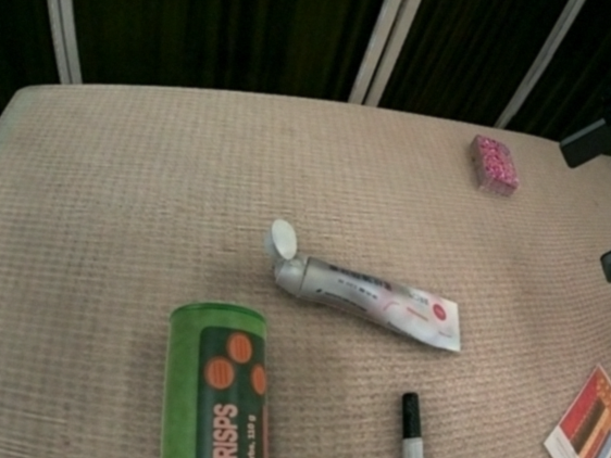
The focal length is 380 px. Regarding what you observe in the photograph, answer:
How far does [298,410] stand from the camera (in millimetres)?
260

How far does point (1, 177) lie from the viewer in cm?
30.4

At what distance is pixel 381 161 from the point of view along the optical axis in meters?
0.443

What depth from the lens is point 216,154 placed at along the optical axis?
1.276 feet

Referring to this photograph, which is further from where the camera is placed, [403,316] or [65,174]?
[65,174]

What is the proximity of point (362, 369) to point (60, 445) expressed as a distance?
0.239 meters

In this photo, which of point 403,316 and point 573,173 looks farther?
point 573,173

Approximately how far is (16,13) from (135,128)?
0.261 meters

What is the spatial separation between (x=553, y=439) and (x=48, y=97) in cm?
68.6

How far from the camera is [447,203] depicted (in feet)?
1.401

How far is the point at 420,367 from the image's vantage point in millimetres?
300

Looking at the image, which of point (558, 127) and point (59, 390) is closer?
point (59, 390)

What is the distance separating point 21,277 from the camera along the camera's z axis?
25.8 cm

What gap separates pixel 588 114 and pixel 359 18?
0.636 m

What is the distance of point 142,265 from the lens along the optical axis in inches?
11.71

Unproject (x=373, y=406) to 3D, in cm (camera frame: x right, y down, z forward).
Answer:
(5.3, 14.0, 27.3)

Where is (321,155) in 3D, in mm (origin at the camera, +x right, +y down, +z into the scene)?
(18, -83, 424)

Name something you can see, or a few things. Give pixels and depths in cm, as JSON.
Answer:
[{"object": "white marker pen", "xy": [415, 453], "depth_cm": 24.1}, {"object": "toothpaste tube", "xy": [422, 326], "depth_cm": 29.7}]
